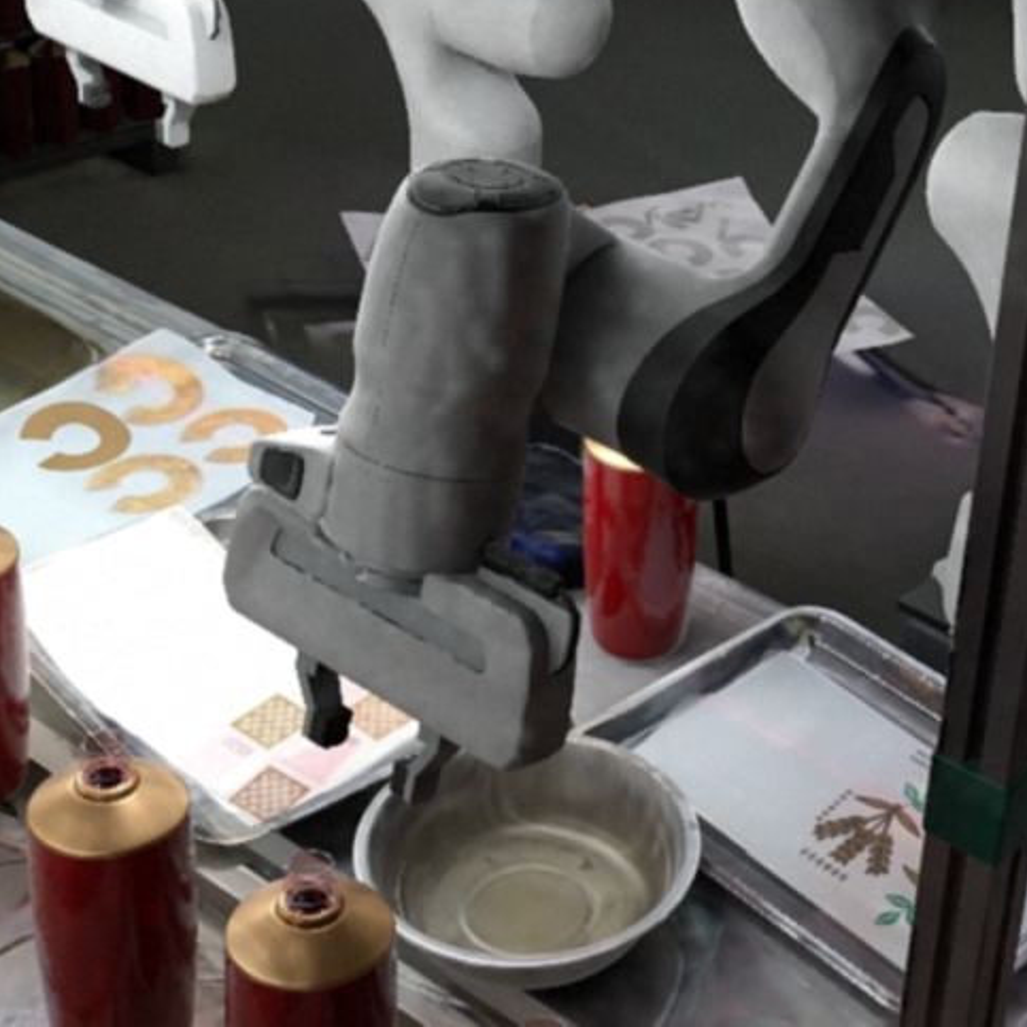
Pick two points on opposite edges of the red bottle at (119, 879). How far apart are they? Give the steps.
True size ≈ 7.9 cm
Edge pixels: (30, 884), (195, 875)
Size in the image = √((195 - 30)² + (884 - 875)²) = 165 px
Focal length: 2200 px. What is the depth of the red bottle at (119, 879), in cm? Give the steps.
Distance from the camera = focal length · true size / size in the image = 2200 · 7.9 / 165 = 105.3 cm
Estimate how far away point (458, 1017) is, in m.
1.21
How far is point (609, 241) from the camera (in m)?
1.04
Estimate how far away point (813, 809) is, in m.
1.44
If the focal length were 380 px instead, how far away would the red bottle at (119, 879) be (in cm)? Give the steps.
Distance from the camera = focal length · true size / size in the image = 380 · 7.9 / 165 = 18.2 cm
